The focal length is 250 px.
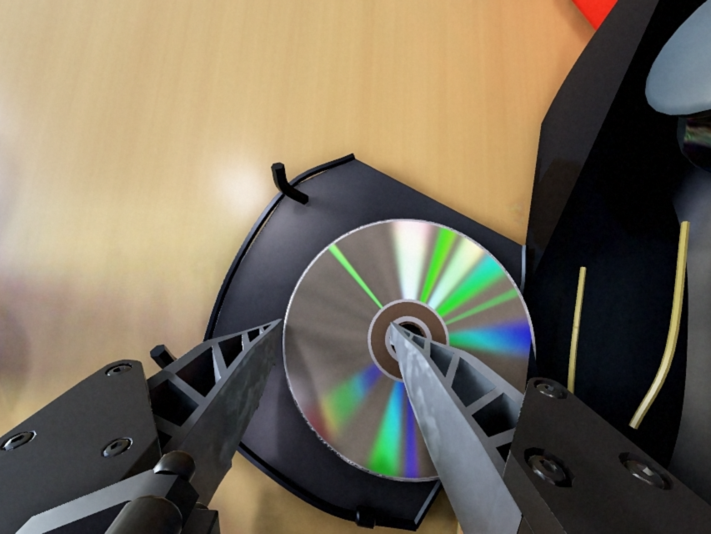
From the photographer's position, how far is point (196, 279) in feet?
0.423

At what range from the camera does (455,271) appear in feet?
0.426

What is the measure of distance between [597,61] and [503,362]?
0.491 ft

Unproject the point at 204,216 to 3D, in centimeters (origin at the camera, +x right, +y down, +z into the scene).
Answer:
(-8.5, -2.8, 13.4)

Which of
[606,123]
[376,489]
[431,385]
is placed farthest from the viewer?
[606,123]

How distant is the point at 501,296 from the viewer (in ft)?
0.426

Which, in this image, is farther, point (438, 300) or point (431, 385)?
point (438, 300)

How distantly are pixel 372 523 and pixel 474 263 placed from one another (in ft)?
0.408

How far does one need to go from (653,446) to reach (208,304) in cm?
22.9

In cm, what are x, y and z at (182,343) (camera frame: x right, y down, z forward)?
(-9.0, 4.0, 12.4)

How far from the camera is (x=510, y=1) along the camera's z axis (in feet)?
0.571

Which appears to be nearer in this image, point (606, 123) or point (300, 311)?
point (300, 311)

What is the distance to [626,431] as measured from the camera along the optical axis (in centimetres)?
13.4

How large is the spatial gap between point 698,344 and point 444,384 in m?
0.162

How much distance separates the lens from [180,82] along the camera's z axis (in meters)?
0.145

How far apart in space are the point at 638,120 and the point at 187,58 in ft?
0.860

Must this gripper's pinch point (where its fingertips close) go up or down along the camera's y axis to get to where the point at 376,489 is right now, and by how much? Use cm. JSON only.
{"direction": "down", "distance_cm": 6.7}

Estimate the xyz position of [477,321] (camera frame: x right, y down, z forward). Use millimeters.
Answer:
(57, 26, 127)

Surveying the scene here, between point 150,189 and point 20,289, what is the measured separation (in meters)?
0.084

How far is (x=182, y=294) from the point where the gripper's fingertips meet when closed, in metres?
0.085

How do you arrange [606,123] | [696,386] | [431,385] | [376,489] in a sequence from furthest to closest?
[606,123] > [696,386] > [376,489] > [431,385]

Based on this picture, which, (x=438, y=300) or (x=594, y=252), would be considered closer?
(x=438, y=300)

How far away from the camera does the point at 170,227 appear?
0.132m

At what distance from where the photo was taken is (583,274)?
0.114 meters

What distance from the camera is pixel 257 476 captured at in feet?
0.388

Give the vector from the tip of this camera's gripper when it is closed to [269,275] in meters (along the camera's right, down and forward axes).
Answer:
(-0.034, -0.029, 0.004)

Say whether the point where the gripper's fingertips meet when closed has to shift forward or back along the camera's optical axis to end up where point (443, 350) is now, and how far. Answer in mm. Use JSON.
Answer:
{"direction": "back", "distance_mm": 33}
